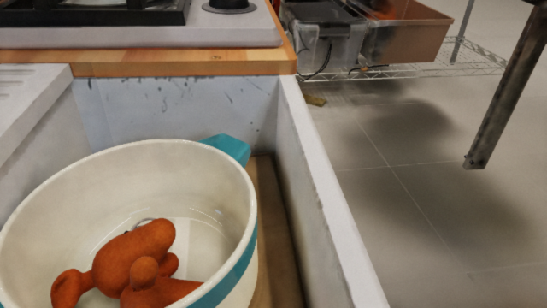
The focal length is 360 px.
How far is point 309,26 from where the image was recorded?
1.270 metres

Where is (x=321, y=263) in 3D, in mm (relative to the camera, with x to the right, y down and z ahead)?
(22, 50, 164)

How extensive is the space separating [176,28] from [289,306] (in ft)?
0.698

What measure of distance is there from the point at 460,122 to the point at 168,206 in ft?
4.517

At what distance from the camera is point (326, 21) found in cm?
128.3

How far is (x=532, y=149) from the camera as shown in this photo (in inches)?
48.84

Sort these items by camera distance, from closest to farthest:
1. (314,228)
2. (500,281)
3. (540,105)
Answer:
(314,228), (500,281), (540,105)

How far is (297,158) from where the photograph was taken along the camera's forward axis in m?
0.216

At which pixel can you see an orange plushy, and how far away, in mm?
(139, 279), 165 mm

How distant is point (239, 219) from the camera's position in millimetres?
234

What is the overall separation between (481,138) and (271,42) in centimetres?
16.9

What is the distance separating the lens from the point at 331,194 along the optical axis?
16.7cm

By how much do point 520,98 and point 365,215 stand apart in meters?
1.110

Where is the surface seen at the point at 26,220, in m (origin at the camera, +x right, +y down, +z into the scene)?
(-0.129, 0.035, 0.188)

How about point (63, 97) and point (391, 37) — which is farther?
point (391, 37)

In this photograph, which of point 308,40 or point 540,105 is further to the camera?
point 540,105

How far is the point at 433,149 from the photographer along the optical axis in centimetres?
122.0

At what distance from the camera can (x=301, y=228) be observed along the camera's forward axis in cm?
21.1
